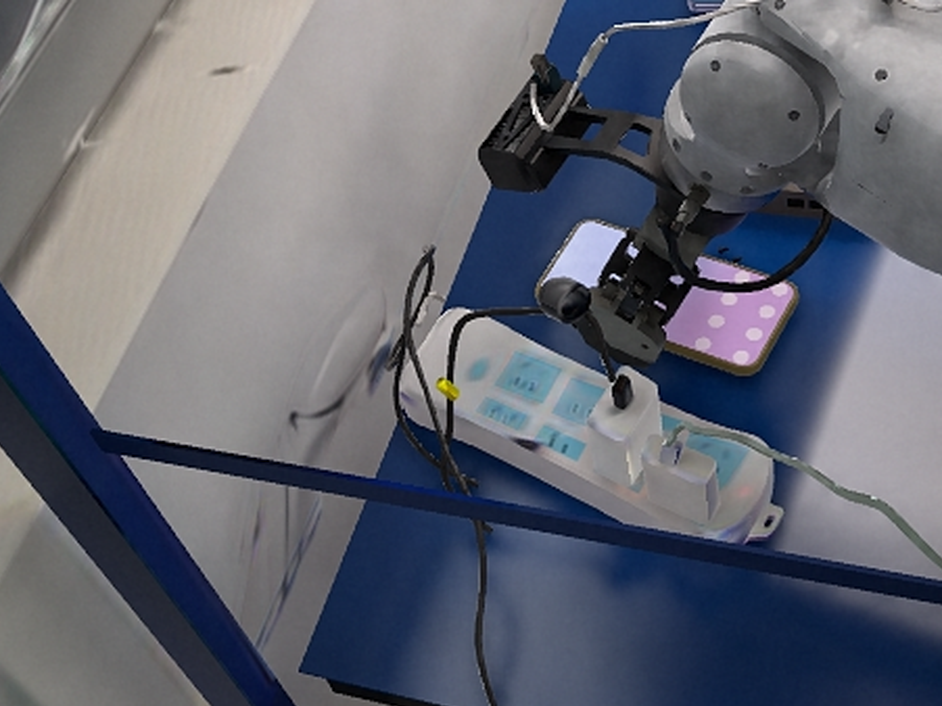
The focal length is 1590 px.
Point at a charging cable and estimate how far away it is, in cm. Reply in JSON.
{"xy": [673, 435], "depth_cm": 84.7}
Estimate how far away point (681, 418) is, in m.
0.942
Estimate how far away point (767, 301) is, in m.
1.001
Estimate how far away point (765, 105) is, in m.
0.748
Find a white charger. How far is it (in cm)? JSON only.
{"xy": [621, 433], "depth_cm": 87.9}
